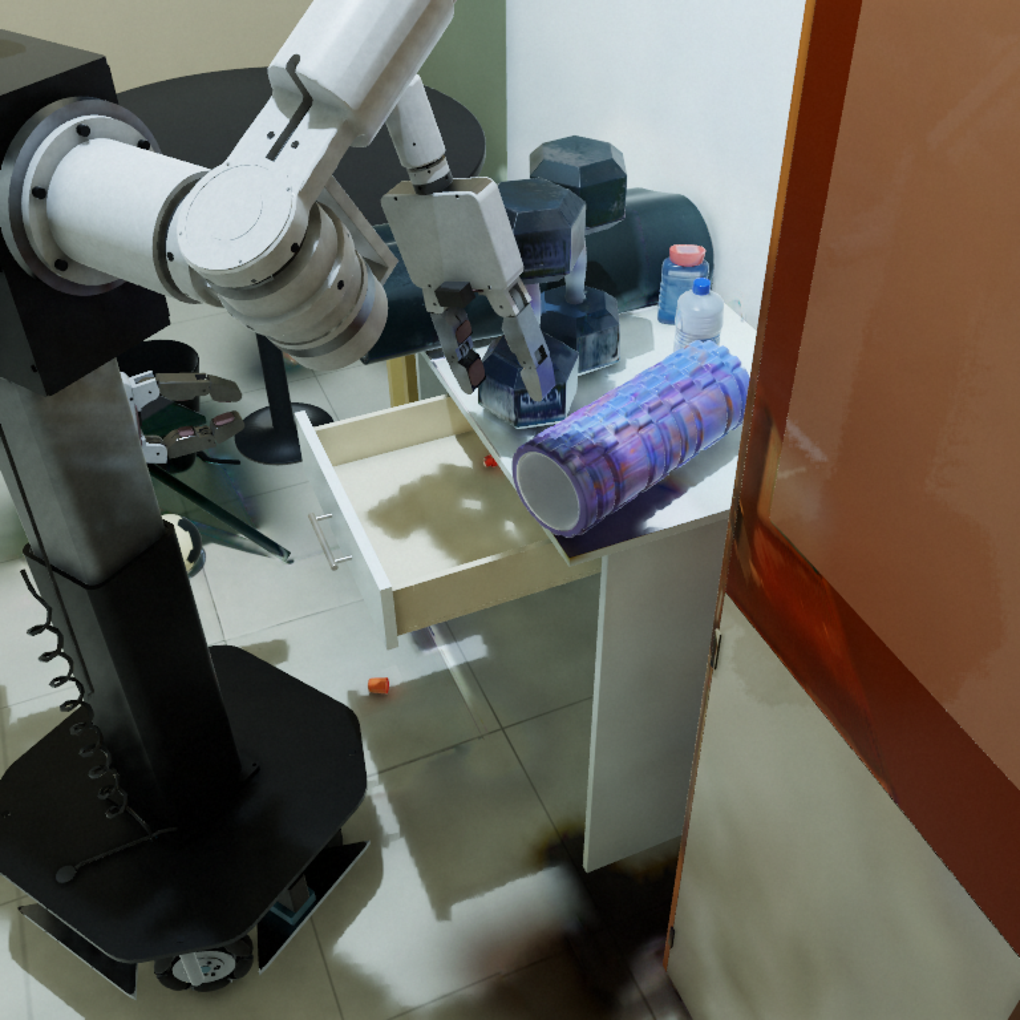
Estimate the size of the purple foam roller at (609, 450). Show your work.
Real span: about 35.7 cm
Opposite edges: (525, 507), (742, 362)
Span in the image = sqrt((742 - 525)^2 + (507 - 362)^2) = 261 px
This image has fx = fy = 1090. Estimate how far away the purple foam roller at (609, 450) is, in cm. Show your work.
Depth = focal length * real span / span in the image = 1090 * 35.7 / 261 = 149.1 cm
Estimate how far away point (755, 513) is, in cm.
109.7
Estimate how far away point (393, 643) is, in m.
1.419
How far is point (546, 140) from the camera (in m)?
2.321
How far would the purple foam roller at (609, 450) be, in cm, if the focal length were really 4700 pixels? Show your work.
Depth = focal length * real span / span in the image = 4700 * 35.7 / 261 = 642.9 cm
